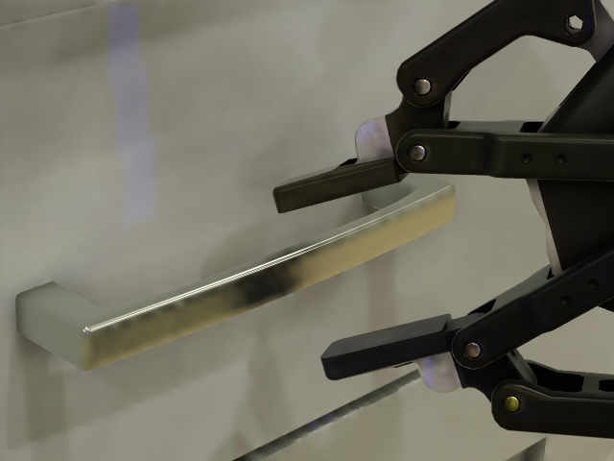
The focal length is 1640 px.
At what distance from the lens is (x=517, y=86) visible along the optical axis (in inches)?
22.97

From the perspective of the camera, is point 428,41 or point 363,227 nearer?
point 363,227

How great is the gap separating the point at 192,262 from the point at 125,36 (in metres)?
0.08

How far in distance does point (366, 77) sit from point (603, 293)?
11.8 cm

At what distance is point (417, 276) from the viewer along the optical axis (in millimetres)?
576

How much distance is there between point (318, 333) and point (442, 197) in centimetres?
6.5

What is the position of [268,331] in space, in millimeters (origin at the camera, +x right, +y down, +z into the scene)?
(-12, 32, 525)

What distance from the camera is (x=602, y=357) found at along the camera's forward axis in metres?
0.69

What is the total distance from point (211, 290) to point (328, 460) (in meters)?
0.14

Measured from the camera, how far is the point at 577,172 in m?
0.44

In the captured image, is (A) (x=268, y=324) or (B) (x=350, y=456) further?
(B) (x=350, y=456)

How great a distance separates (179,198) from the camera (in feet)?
1.56

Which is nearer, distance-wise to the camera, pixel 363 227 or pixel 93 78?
pixel 93 78

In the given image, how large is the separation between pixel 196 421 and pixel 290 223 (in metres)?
0.07

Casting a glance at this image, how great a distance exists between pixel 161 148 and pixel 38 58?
0.06 meters

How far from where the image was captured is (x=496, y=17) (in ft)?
1.44

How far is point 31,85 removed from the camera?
0.42m

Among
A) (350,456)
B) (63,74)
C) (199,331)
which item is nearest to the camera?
(63,74)

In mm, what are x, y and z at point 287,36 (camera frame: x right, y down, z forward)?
(-6, -58, 487)

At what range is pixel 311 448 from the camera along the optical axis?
1.846 ft

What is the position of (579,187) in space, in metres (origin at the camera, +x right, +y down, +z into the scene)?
(0.074, -0.012, 0.446)

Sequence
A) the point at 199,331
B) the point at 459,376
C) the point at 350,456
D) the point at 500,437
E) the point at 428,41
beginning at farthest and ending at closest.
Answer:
the point at 500,437
the point at 350,456
the point at 428,41
the point at 199,331
the point at 459,376

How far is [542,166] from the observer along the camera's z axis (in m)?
0.44
